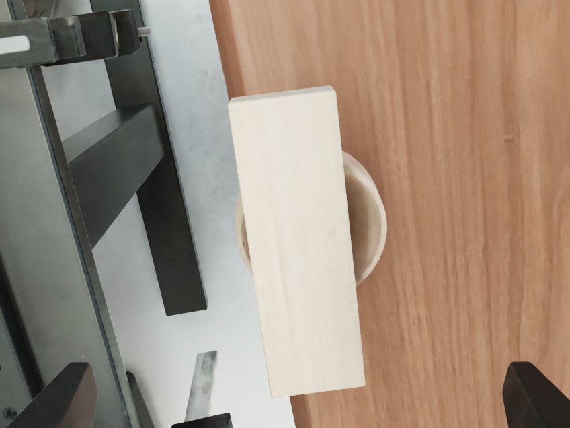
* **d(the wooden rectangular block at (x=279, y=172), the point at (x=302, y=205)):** 1.1 cm
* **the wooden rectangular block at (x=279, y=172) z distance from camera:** 17.6 cm
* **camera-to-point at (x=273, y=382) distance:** 19.4 cm
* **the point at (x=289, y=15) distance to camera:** 24.9 cm
